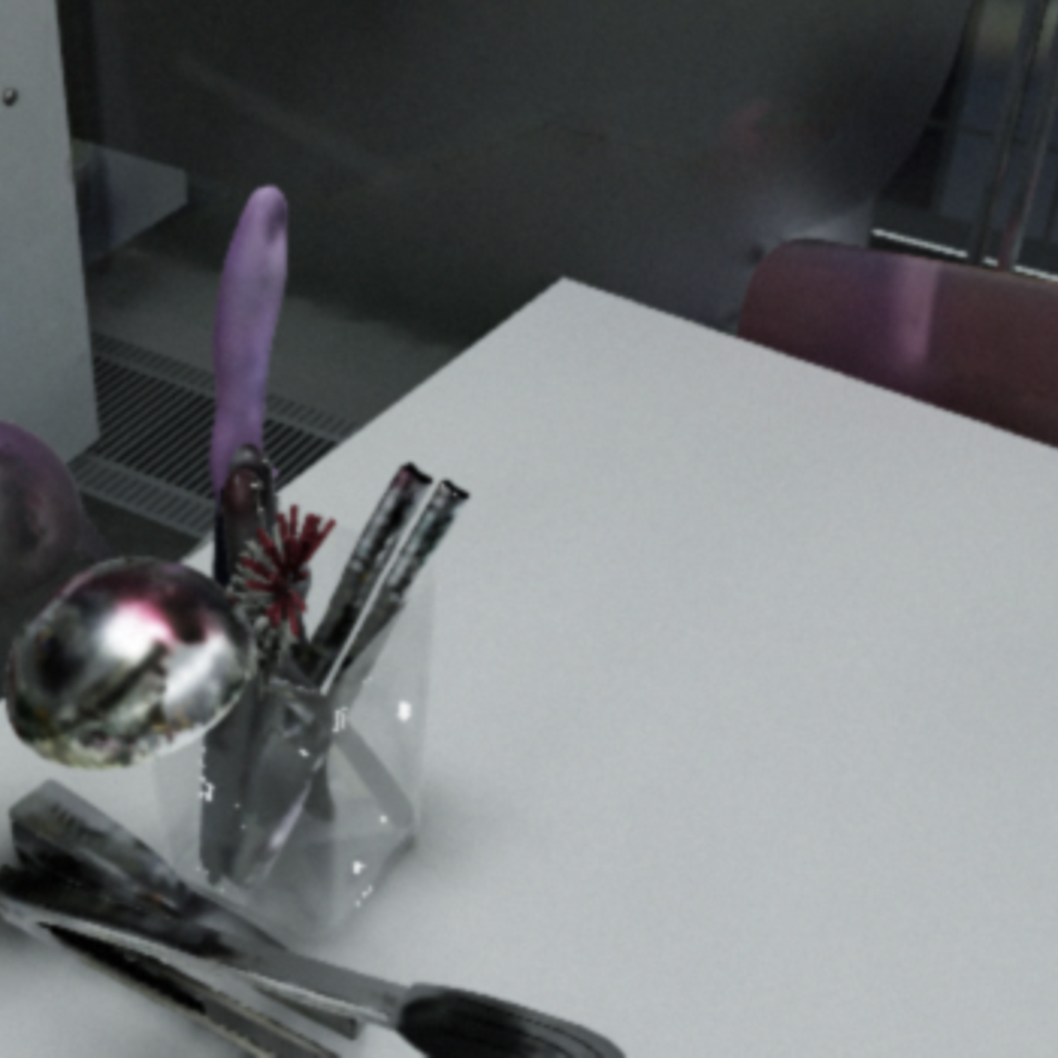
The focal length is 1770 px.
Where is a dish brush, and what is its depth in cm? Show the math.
Position in the image: (279, 566)
Edge pixels: (265, 697), (285, 513)
Apparent size = sqrt((285 - 265)**2 + (697 - 513)**2) = 185 px
Physical size ~ 7.4 cm
Distance = focal length * physical size / apparent size = 1770 * 7.4 / 185 = 70.8 cm
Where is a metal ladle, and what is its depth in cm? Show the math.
Position in the image: (134, 660)
Edge pixels: (36, 752), (211, 577)
Apparent size = sqrt((211 - 36)**2 + (752 - 577)**2) = 247 px
Physical size ~ 8.4 cm
Distance = focal length * physical size / apparent size = 1770 * 8.4 / 247 = 60.2 cm
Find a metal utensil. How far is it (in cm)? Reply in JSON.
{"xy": [358, 575], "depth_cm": 77.1}
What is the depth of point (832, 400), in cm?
119.7
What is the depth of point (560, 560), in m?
1.050
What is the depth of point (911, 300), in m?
1.312
